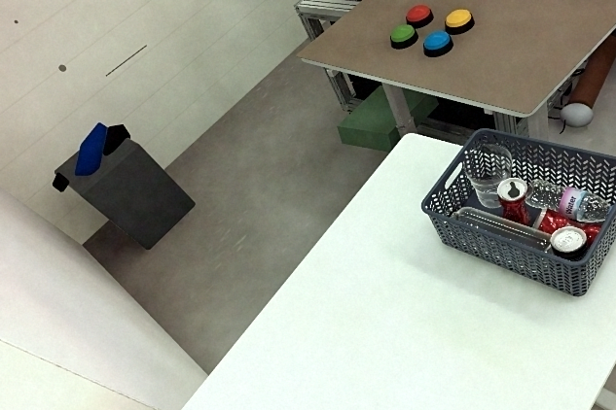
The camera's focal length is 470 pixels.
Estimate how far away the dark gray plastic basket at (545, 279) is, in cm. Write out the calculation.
Physical size ≈ 24.0 cm
Edges: (501, 267), (551, 142)
Apparent size = √((551 − 501)² + (267 − 142)²) = 135 px
Distance from the camera = focal length × physical size ÷ apparent size = 470 × 24.0 ÷ 135 = 83.6 cm
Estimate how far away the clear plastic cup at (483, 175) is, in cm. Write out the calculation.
Physical size ≈ 10.6 cm
Edges: (477, 196), (495, 143)
Apparent size = √((495 − 477)² + (196 − 143)²) = 56 px
Distance from the camera = focal length × physical size ÷ apparent size = 470 × 10.6 ÷ 56 = 89.0 cm
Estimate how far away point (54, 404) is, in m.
0.858
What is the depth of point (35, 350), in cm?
80.9
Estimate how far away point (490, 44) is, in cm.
127.3
